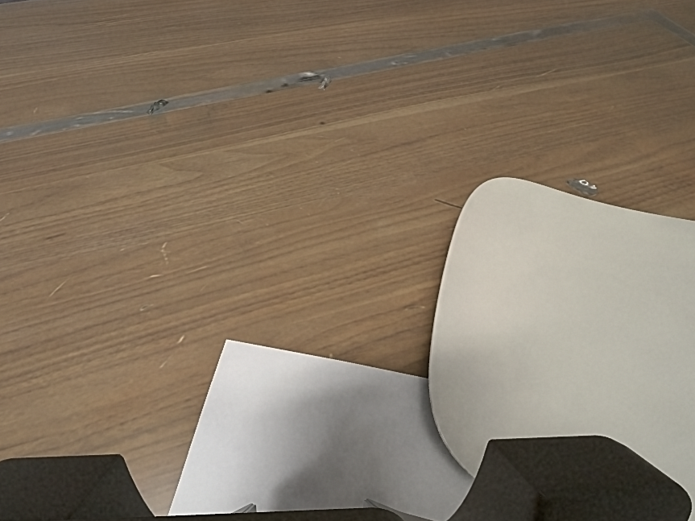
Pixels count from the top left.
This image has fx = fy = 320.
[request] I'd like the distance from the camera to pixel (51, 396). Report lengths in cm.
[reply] about 15.0 cm
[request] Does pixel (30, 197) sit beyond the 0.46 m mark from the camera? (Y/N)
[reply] N
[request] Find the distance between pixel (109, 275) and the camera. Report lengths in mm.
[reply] about 198 mm
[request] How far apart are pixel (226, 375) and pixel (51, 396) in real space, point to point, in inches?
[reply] about 4.0 in
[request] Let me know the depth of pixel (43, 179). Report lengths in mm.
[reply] about 241 mm
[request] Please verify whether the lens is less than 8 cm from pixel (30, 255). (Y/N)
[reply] N
